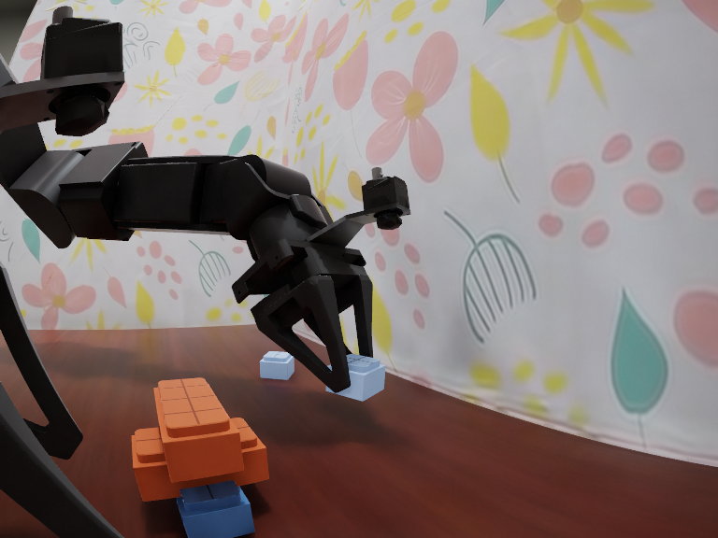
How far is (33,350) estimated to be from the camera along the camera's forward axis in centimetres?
8.4

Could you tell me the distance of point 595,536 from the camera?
9.8 cm

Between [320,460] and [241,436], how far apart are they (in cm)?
7.5

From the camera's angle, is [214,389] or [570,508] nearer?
[570,508]

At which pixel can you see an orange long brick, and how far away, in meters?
(194, 454), 0.109 meters

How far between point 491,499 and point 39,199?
503 mm

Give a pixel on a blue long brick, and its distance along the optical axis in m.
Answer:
[220,518], 0.112 m

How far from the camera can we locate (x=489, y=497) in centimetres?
14.8

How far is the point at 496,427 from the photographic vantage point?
234mm

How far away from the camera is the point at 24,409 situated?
17.1 cm

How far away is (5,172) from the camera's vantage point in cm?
24.1

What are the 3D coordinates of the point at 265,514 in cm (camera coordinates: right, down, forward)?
(-4.6, 12.3, 13.6)

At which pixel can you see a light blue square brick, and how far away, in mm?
(367, 367), 229 mm

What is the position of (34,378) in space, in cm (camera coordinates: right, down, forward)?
(-12.3, 4.2, 8.3)

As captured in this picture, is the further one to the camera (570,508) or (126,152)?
(126,152)

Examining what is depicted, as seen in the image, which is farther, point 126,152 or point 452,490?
point 126,152

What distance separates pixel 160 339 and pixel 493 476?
0.512 m

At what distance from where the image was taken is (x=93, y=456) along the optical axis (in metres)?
0.150

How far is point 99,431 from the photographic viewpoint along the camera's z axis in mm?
182

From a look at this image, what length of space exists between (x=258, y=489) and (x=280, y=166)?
245 mm
